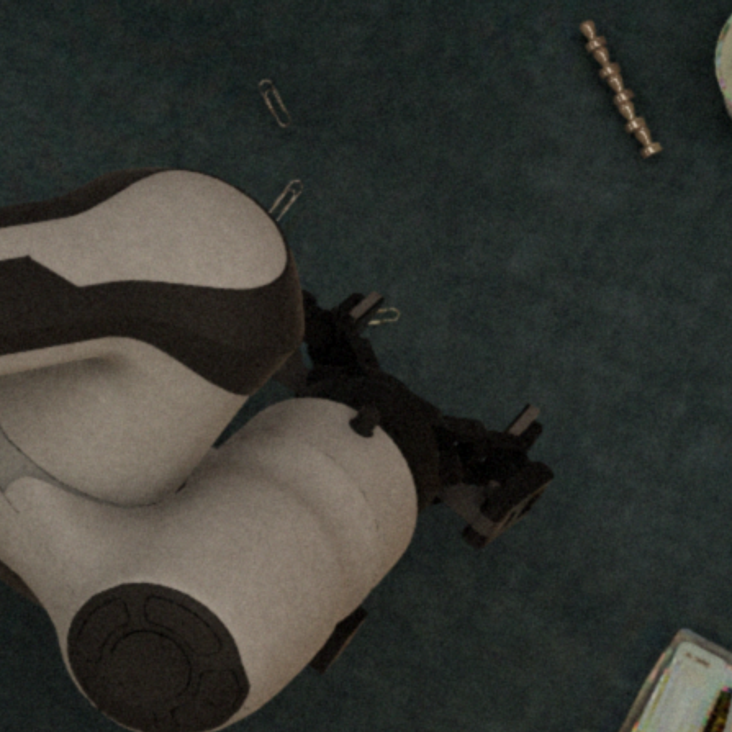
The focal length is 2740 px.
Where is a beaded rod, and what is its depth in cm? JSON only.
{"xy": [616, 77], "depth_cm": 149.6}
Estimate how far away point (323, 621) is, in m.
1.079
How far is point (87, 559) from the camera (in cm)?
104.3
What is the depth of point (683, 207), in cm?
149.7
